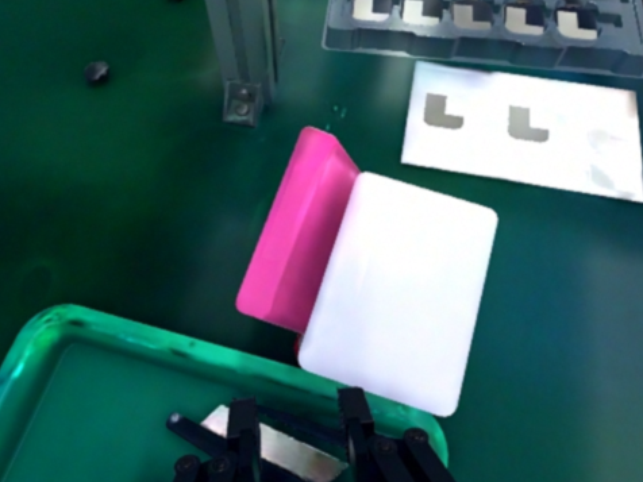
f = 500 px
[request] camera to the white backing sheet at pixel (601, 132) distance pls
Use a full sentence.
[reply] From the lens, the white backing sheet at pixel (601, 132) is about 42.4 cm away.
[request] what is distance of the grey metal post at pixel (257, 54) to the camera
Use a full sentence.
[reply] In camera coordinates, the grey metal post at pixel (257, 54) has a depth of 38.2 cm.
[request] What's the distance from my viewpoint to the watch display at pixel (577, 19)? Use a full sentence.
[reply] The watch display at pixel (577, 19) appears at a camera distance of 46.5 cm.
[request] Camera distance of pixel (124, 470)? Use a full sentence.
[reply] The z-distance from the camera to pixel (124, 470) is 30.3 cm.
[request] What distance is pixel (404, 388) from the camera at? Use a full sentence.
[reply] Along the camera's viewing axis, pixel (404, 388) is 20.5 cm out.
[request] Tell me the distance between the camera and pixel (12, 278). Use a full sentence.
[reply] Pixel (12, 278) has a depth from the camera of 35.7 cm.
[request] what depth is pixel (288, 332) at
Use a full sentence.
[reply] Pixel (288, 332) lies at roughly 34.7 cm from the camera.
